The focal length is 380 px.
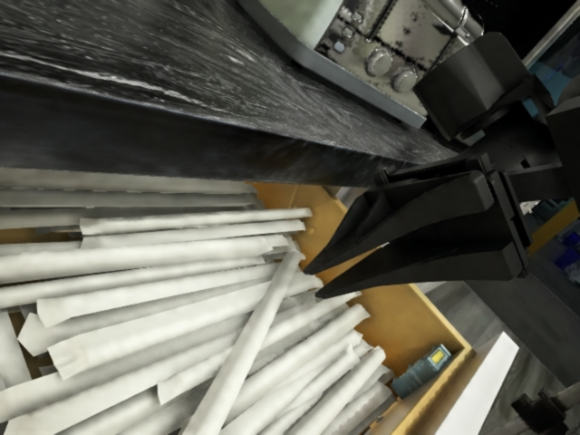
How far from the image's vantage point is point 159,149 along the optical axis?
19.2 cm

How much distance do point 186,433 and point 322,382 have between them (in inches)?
4.87

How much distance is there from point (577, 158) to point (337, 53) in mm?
293

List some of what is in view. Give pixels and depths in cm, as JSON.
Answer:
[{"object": "wrapped straw", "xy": [238, 368], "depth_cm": 22.0}]

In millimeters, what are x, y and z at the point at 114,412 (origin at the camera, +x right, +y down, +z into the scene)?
(-86, 96, 189)

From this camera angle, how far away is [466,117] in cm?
28.7

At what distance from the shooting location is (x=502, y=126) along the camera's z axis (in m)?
0.30

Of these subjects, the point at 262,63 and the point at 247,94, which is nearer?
the point at 247,94

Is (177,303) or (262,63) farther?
(262,63)

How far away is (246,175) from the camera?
25.4cm

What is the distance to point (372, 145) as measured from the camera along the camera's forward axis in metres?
0.37

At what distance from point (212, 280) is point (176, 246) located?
0.132ft

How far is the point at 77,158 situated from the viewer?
0.552 ft

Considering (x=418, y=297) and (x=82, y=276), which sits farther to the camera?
(x=418, y=297)

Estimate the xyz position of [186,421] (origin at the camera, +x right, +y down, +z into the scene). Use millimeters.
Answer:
(-55, 108, 204)

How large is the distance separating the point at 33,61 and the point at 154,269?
0.514 ft

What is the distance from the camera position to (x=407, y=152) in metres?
0.45

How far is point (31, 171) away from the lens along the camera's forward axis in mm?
234
